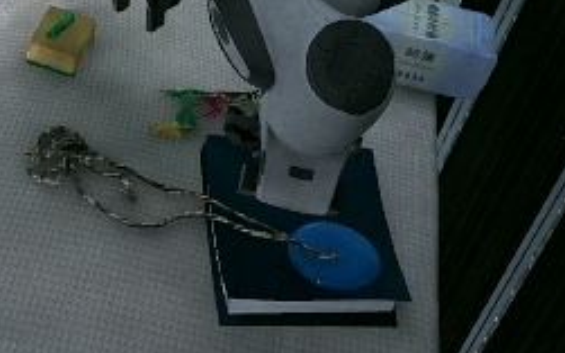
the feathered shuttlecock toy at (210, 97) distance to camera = 1.4 m
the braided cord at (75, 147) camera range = 1.2 m
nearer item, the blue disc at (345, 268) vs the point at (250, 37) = the point at (250, 37)
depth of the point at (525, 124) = 1.9 m
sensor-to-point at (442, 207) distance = 2.3 m
